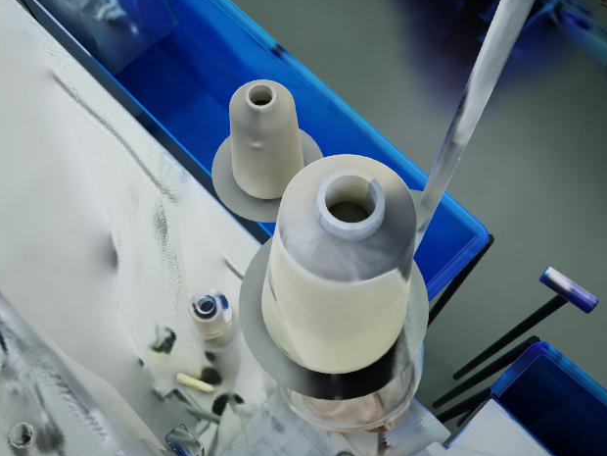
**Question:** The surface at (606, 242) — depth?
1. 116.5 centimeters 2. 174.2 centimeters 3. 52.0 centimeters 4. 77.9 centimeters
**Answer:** 2. 174.2 centimeters

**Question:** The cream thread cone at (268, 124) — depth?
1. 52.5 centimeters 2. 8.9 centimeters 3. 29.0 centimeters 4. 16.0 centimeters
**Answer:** 1. 52.5 centimeters

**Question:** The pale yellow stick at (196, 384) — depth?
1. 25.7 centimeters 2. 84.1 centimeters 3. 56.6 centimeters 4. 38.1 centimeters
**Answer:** 2. 84.1 centimeters

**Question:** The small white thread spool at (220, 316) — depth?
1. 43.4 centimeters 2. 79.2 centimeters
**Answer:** 2. 79.2 centimeters

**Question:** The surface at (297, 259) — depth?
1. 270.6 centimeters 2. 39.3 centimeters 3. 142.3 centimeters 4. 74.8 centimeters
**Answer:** 2. 39.3 centimeters

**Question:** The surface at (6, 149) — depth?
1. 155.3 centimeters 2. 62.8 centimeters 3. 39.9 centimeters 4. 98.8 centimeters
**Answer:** 4. 98.8 centimeters

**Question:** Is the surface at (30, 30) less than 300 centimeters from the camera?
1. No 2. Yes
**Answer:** 2. Yes

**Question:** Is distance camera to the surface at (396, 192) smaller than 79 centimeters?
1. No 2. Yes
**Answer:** 2. Yes

